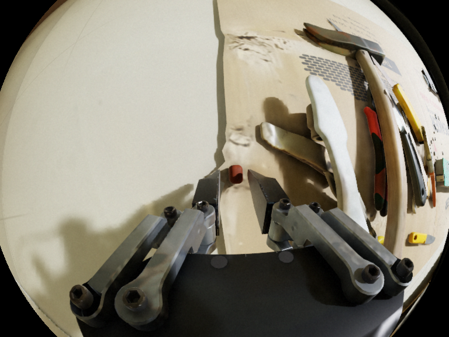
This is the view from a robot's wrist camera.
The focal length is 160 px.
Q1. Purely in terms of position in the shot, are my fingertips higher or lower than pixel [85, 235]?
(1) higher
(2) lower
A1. 1

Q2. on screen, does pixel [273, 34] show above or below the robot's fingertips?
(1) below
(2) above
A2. 2

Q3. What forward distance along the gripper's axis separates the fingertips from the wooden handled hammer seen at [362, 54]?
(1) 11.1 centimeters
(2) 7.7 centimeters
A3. 2

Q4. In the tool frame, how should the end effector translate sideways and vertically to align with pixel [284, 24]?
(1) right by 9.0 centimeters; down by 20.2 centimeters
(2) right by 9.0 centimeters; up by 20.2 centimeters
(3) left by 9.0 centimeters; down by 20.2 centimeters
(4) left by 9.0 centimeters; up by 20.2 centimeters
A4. 2

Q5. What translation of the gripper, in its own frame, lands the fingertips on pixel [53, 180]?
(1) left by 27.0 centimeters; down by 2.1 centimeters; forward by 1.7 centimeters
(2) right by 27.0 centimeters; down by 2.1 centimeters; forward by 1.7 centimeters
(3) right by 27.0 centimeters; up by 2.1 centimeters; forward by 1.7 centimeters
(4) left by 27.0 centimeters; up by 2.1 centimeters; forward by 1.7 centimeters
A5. 1

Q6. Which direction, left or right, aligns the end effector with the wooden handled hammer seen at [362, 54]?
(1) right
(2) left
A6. 1

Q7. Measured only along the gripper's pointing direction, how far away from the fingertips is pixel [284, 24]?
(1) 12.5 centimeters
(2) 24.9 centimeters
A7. 1

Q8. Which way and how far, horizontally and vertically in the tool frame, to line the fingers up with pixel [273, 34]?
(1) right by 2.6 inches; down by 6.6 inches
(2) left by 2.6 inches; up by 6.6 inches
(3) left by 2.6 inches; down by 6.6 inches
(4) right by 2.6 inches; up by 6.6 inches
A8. 4

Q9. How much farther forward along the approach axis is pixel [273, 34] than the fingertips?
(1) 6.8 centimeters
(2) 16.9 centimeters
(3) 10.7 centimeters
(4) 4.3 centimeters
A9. 3

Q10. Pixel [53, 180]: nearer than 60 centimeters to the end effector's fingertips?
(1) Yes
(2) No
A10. 1

